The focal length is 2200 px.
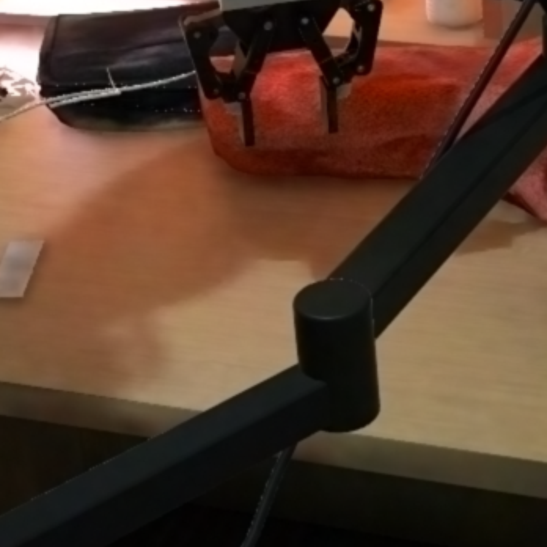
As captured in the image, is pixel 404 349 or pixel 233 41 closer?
pixel 404 349

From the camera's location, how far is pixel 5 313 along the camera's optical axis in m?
1.612

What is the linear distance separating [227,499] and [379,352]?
1.128 m

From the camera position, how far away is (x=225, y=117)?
174.6 centimetres

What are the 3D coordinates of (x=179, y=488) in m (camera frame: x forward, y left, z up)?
(0.855, 0.036, -0.084)

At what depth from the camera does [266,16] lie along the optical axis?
4.918 ft

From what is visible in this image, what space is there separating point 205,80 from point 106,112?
1.108 ft

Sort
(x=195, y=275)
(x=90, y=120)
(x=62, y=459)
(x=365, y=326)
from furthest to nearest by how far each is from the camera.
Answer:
(x=62, y=459)
(x=90, y=120)
(x=195, y=275)
(x=365, y=326)

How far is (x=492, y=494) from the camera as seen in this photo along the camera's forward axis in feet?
8.092

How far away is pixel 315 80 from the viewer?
1.771m

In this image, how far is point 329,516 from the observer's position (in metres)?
2.574

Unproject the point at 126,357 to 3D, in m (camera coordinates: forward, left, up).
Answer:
(1.545, 0.103, -0.059)

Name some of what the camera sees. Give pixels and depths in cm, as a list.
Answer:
- whitish flat strip (18, 277): 165.2 cm

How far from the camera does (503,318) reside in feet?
5.067

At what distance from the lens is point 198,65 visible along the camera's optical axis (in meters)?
1.511

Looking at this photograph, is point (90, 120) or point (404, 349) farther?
point (90, 120)

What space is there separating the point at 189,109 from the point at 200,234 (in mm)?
189

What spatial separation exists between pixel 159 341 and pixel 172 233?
15.7cm
